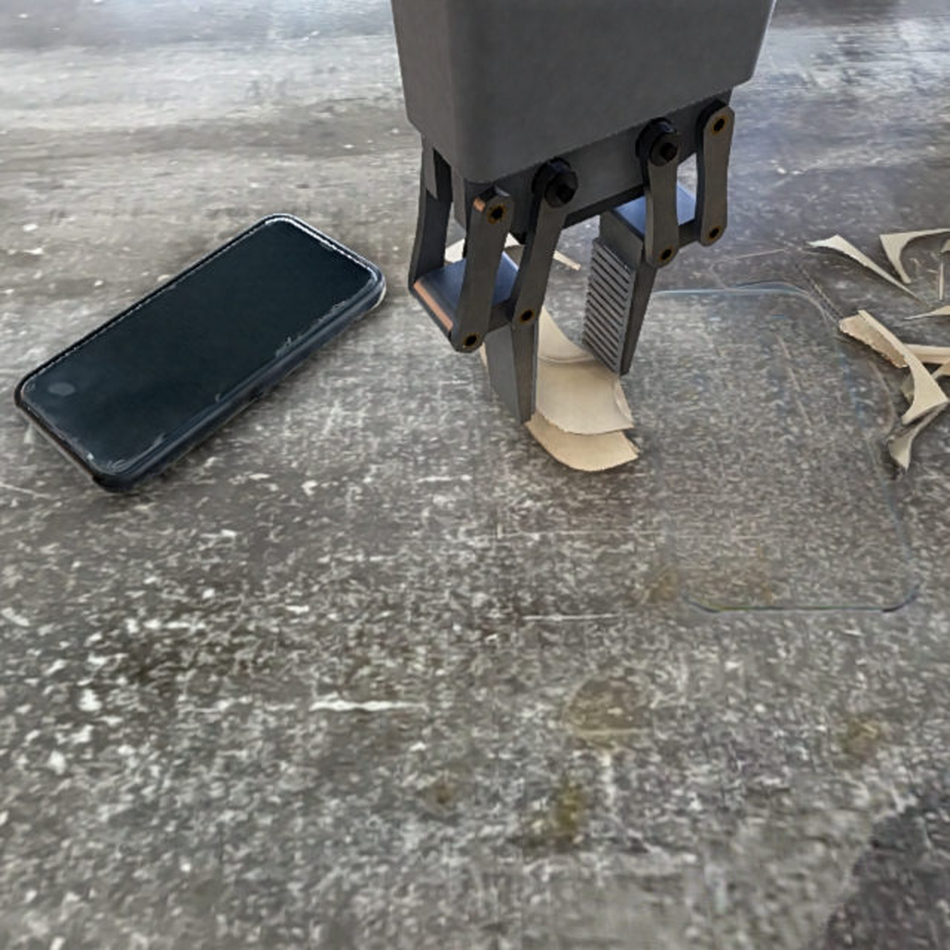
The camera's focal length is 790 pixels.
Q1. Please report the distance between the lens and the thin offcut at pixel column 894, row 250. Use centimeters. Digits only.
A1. 37.4

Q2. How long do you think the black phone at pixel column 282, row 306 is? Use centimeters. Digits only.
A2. 15.4

